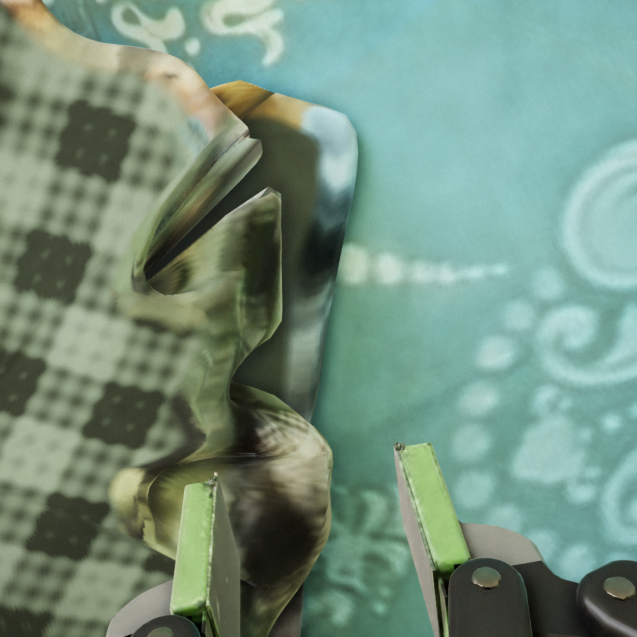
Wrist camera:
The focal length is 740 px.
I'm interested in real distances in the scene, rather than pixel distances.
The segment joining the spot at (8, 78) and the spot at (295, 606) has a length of 227 mm.
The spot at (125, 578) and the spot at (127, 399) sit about 63 mm from each other.
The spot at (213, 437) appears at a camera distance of 257 mm.
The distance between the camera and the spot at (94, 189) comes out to 249 mm.
